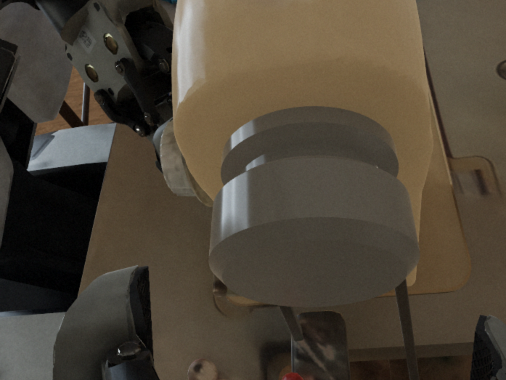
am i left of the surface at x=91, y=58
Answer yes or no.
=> No
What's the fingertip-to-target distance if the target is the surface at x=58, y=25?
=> 0.232 m
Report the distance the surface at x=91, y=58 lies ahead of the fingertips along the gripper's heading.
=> 0.160 m
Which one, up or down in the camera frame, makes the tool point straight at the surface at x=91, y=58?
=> Up
